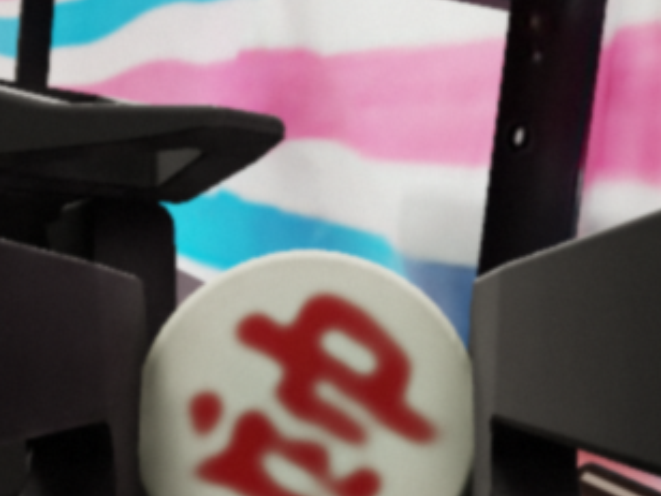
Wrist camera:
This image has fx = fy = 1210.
farther target (point (179, 250), point (217, 415)):
Point (179, 250).
distance between point (614, 196) and the red general located at (312, 396):
518 mm.
camera proximity point (614, 196) vs the red general located at (312, 396):
The red general located at (312, 396).
